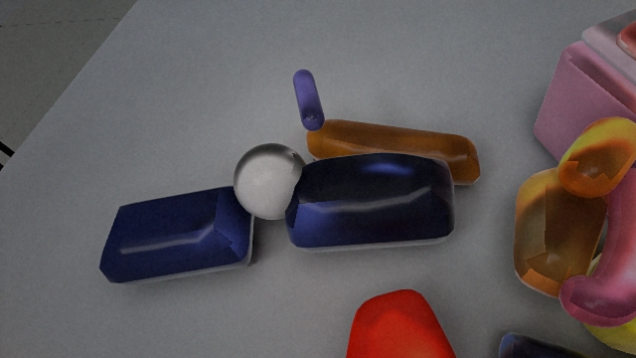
### Please compare the point at x=180, y=68 and the point at x=99, y=312 and say which is nearer to the camera.
the point at x=99, y=312

### Work out how far the point at x=198, y=155 is from the camera's viewpoint.
approx. 9.1 in

### Tell me which of the point at x=136, y=11 and the point at x=136, y=159 is more distant from the lens.
the point at x=136, y=11

### From the camera, how far is the point at x=397, y=14?
approx. 10.8 in

### Distance of the point at x=297, y=30 from the lens?
approx. 11.4 in

### How much is the distance from the point at x=99, y=312 to the point at x=180, y=68?
approx. 7.4 in

### Could you tell me how far apart the point at x=397, y=14 and the point at x=198, y=155 really are?
approx. 6.9 in

